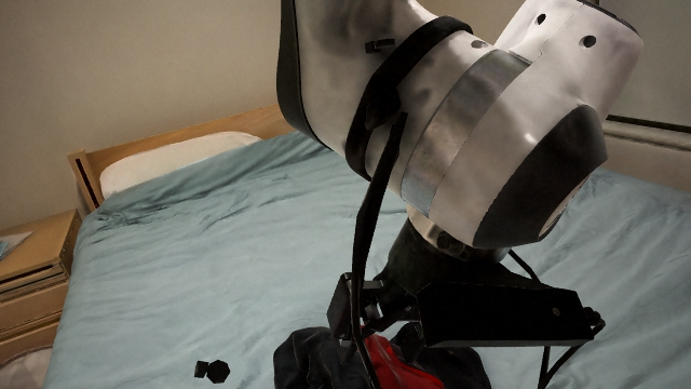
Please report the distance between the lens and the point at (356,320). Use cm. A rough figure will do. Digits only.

19

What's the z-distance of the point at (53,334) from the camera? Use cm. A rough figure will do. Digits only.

166

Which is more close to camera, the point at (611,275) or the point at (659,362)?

point at (659,362)

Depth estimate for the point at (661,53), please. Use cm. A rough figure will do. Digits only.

150

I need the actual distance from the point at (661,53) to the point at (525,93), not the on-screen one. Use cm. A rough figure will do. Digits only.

168

